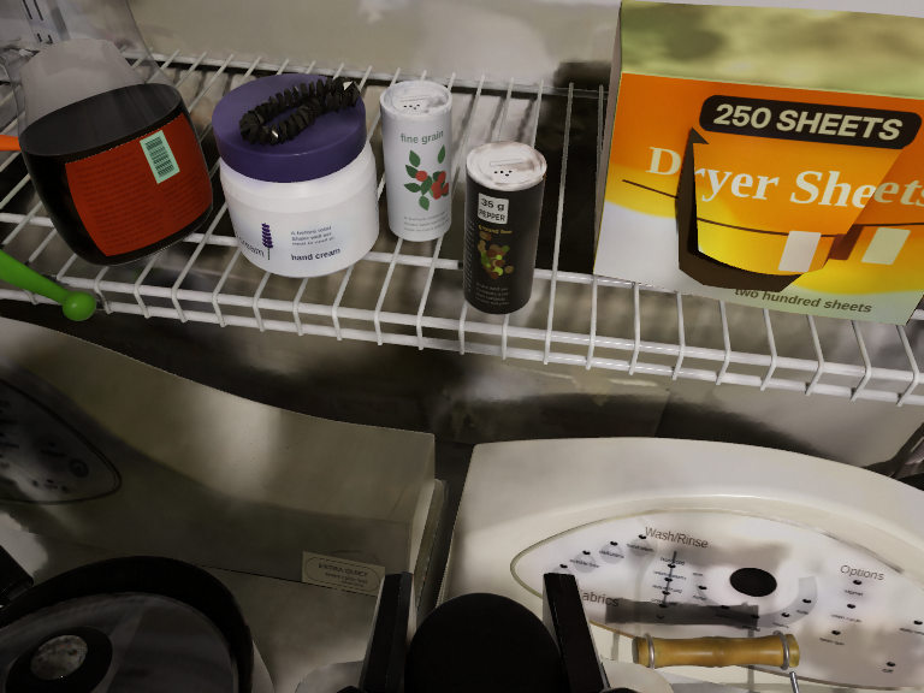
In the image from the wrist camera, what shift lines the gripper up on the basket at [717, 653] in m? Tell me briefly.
Roughly 0.163 metres right and 0.215 metres down.
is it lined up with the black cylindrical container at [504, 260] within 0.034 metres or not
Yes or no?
No.
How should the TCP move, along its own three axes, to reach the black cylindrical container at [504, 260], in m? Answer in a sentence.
The hand-frame displacement from the fingertips to the black cylindrical container at [504, 260] is 0.019 metres right, 0.045 metres up and 0.245 metres forward.
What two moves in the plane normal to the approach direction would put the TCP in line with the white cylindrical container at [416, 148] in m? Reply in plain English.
Needs 0.030 metres left and 0.103 metres up to point at the white cylindrical container at [416, 148].
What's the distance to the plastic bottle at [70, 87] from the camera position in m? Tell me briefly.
0.366 metres.
